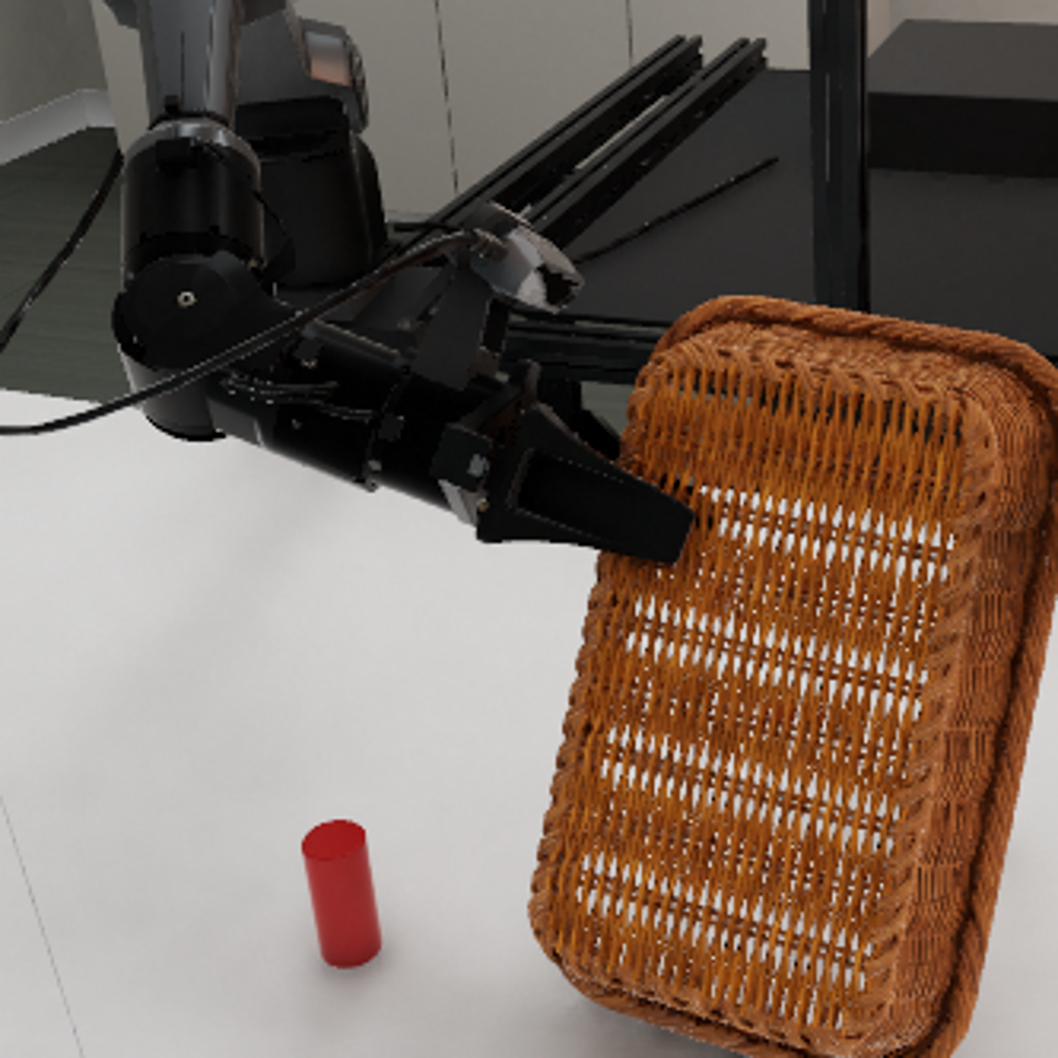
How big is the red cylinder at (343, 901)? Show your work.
Physical size: about 6.6 cm
Edges: (330, 820), (354, 968)
Size in pixels = sqrt((354 - 330)^2 + (968 - 820)^2) = 150 px
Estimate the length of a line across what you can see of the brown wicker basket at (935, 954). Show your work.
Physical size: about 17.4 cm
Edges: (581, 636), (1032, 728)
Size in pixels = sqrt((1032 - 581)^2 + (728 - 636)^2) = 460 px
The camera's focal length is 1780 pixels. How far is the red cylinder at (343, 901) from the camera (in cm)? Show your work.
Depth = focal length * physical size / size in pixels = 1780 * 6.6 / 150 = 78.3 cm
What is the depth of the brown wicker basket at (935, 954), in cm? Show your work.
Depth = focal length * physical size / size in pixels = 1780 * 17.4 / 460 = 67.3 cm
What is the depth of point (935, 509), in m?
0.64
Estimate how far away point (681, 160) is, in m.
1.59
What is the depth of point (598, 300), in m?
1.30
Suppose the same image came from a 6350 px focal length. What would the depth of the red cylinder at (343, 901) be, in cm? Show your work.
Depth = focal length * physical size / size in pixels = 6350 * 6.6 / 150 = 279.4 cm
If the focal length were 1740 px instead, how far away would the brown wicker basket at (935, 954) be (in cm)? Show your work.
Depth = focal length * physical size / size in pixels = 1740 * 17.4 / 460 = 65.8 cm
